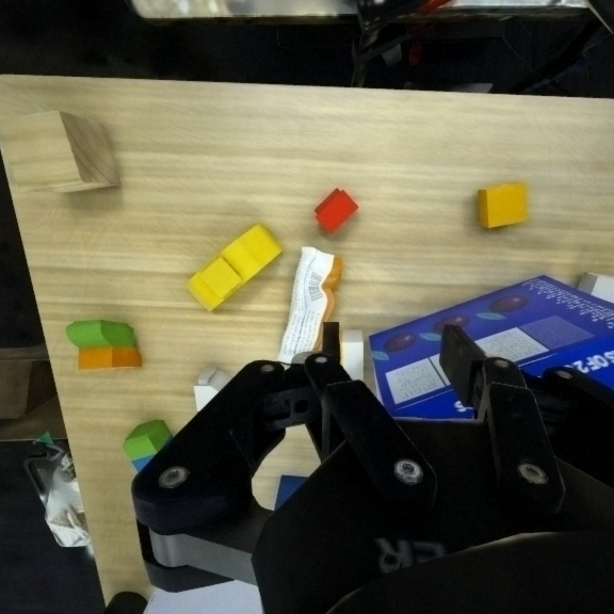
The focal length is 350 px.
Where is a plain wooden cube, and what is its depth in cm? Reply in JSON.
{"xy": [75, 151], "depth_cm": 26.4}
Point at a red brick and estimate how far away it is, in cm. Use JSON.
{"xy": [342, 203], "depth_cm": 28.7}
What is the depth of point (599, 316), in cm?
23.5
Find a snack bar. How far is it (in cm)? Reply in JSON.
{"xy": [320, 306], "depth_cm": 33.5}
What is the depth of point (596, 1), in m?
0.071
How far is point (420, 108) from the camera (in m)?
0.294
